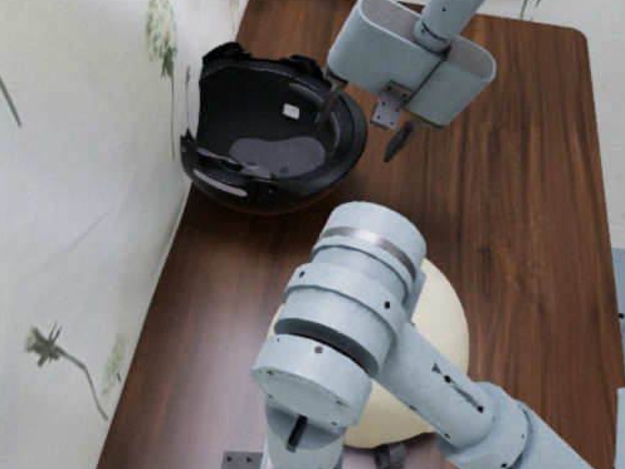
**Would you say the surface at (506, 28) or the black helmet at (269, 108) is farther from the camera?**
The surface at (506, 28)

**Please report the distance between the lens and the surface at (177, 228).**
86.7 centimeters

**What's the depth of the surface at (294, 164) in this frame?**
88.7 centimeters

**From where this photo was taken, how far away is the surface at (249, 162)?**
89.3 centimeters

**the surface at (291, 122) further than 61 centimeters from cam**
Yes

